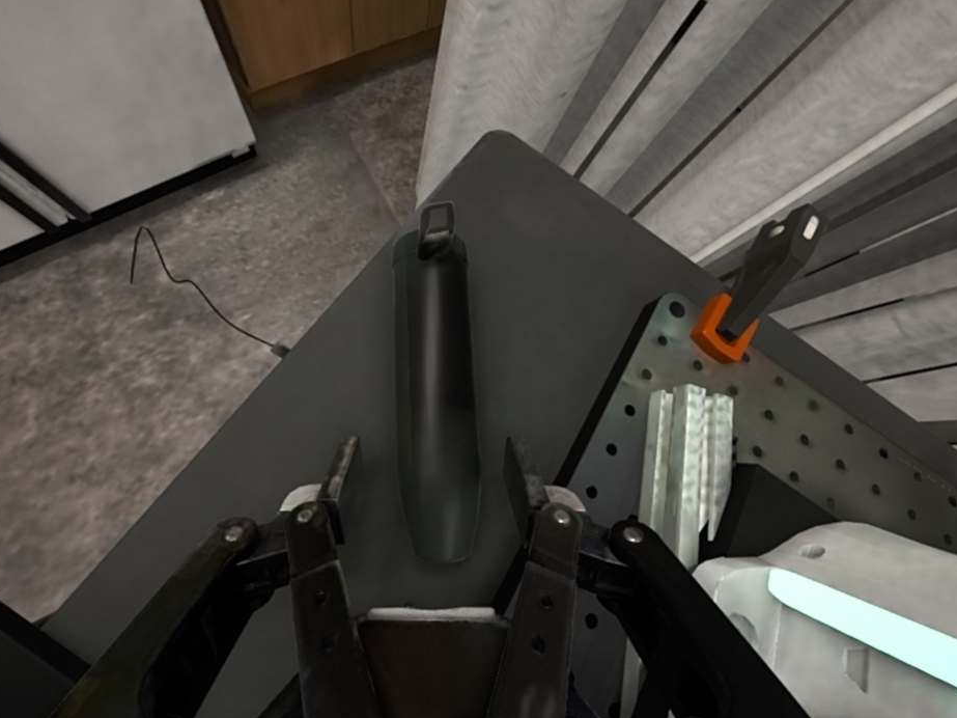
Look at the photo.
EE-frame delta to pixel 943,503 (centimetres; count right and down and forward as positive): (31, 6, 2)
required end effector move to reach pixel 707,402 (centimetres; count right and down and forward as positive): (14, -1, 2)
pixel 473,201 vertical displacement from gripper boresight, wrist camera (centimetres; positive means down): -10
